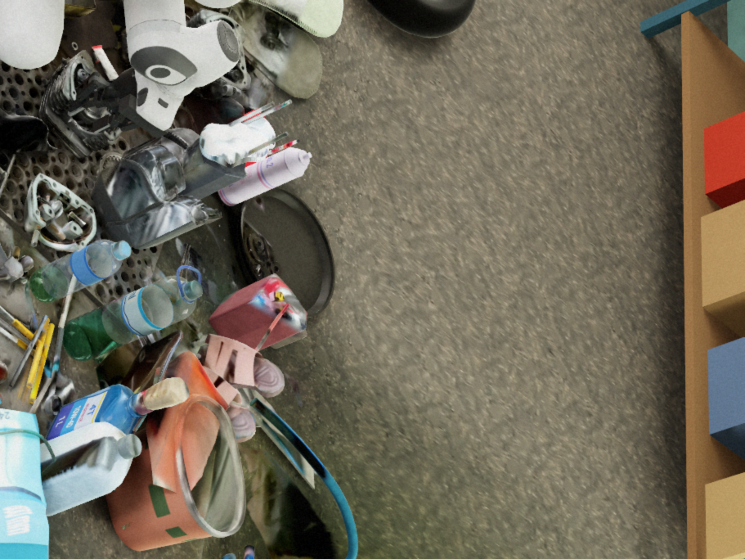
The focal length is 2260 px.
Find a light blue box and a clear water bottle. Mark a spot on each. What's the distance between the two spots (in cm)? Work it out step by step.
Light blue box: pixel (4, 541), depth ≈ 342.1 cm
Clear water bottle: pixel (83, 275), depth ≈ 380.0 cm
Gap in the image plane ≈ 43.4 cm
Depth gap = 380.0 - 342.1 = 37.9 cm
Straight-line distance = √(gap in the image plane² + depth gap²) = √(43.4² + 37.9²) = 57.6 cm
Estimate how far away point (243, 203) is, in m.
4.400
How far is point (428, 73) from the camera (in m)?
5.044
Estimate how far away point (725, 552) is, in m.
5.034
